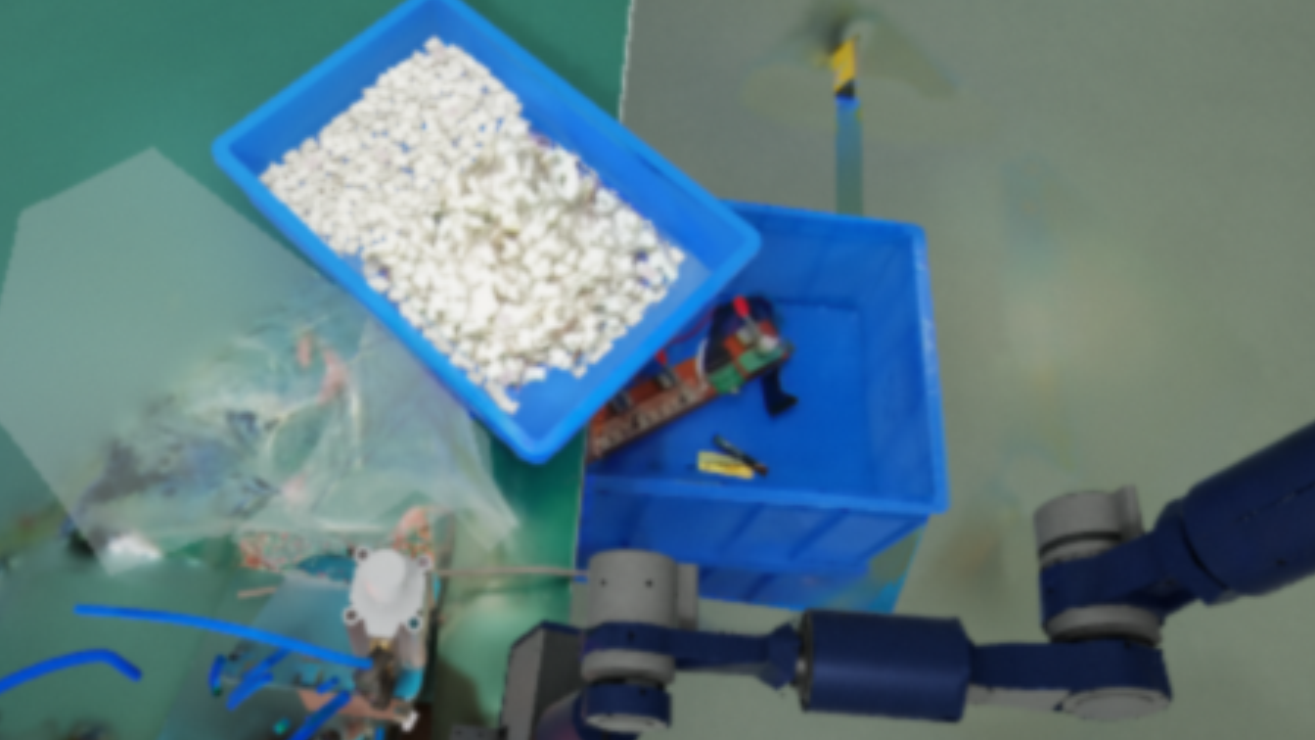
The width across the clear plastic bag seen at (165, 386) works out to 0.29 metres.
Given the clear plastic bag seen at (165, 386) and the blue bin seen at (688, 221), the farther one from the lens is the blue bin.
